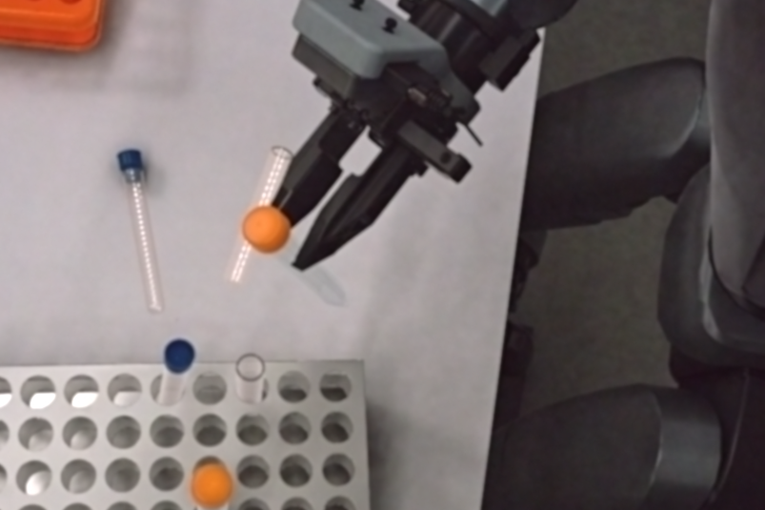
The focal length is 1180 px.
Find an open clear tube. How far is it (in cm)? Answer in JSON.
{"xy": [247, 393], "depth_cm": 64.4}
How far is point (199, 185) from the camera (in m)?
0.775
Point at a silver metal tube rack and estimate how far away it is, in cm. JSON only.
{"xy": [66, 446], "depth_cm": 63.9}
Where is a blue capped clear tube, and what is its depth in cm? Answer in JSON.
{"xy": [152, 297], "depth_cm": 73.5}
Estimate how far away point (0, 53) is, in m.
0.789
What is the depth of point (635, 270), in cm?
151.2
